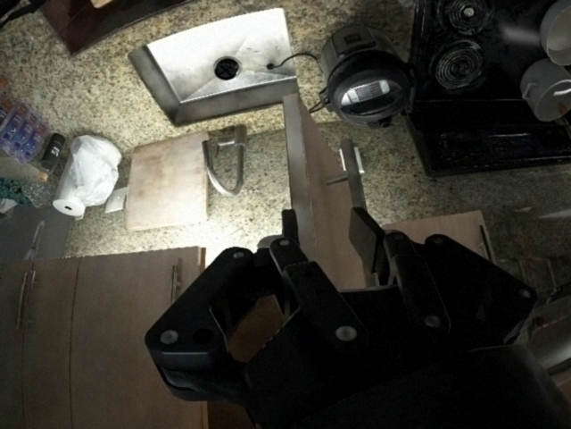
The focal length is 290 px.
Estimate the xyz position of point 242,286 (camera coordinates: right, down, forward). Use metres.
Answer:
(-0.017, 0.029, 0.113)

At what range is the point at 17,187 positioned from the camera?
100.8 cm

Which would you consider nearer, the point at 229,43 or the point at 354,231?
the point at 354,231

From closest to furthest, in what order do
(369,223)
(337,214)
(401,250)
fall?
1. (401,250)
2. (369,223)
3. (337,214)

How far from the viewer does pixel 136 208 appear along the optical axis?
1.054 meters

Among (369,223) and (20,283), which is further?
(20,283)

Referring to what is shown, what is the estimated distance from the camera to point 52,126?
0.931 m

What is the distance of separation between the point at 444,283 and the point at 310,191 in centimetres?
13.0

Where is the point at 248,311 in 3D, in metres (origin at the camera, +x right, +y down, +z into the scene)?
(-0.015, 0.040, 0.115)

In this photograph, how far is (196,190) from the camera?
103.3 centimetres

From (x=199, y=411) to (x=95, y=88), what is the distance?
3.484 ft

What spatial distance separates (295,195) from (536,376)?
205mm

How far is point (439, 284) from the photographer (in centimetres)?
12.3

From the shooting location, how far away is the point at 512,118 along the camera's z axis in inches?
34.99

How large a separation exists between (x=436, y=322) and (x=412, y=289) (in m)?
0.016

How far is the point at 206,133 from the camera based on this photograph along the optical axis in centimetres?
109.7

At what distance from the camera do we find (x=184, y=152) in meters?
1.088
